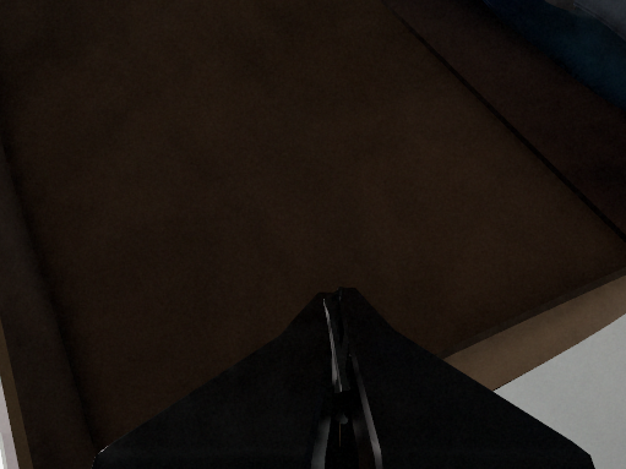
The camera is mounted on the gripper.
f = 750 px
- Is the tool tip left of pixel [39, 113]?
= no
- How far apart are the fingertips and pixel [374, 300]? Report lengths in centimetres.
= 5.5
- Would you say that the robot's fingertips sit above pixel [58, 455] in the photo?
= yes
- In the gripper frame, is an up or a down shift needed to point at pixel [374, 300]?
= down
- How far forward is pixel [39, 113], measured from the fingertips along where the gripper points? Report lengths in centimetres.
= 13.4
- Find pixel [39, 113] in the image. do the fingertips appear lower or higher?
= lower
